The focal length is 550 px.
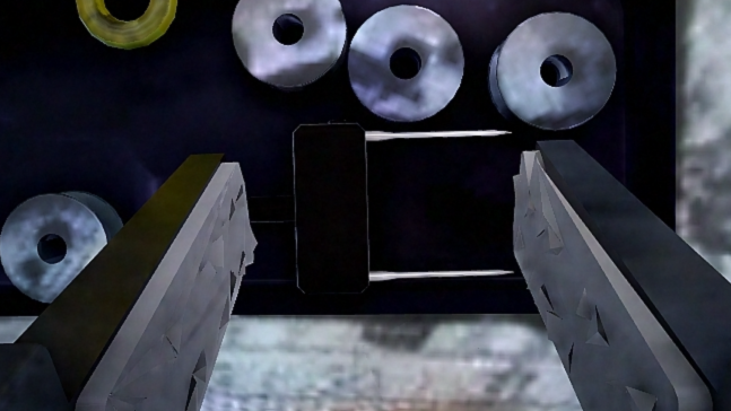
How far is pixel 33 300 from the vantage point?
112mm

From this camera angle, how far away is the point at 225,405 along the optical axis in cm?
10.8

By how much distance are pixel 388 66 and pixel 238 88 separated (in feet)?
0.107

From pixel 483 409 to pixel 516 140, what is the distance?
0.053 metres

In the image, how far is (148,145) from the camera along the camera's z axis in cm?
11.5

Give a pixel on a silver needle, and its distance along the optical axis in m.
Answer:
[374,276], 0.110 m

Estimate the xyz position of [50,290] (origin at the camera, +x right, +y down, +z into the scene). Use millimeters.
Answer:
(-62, 17, 108)

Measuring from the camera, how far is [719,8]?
0.096 meters

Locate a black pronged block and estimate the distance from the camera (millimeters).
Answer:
(323, 232), 107 millimeters

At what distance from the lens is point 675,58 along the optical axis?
97 millimetres

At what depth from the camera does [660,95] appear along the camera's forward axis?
10.2cm

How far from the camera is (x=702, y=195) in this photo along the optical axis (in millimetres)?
98

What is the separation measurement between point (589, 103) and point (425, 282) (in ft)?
0.155

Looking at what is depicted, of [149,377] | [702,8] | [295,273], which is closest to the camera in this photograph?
[149,377]

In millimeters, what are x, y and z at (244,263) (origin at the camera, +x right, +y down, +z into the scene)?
(-15, 7, 66)

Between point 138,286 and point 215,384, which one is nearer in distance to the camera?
point 138,286

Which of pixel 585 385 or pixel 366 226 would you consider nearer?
pixel 585 385

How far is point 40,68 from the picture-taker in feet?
0.375

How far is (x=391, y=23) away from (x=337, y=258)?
0.046 metres
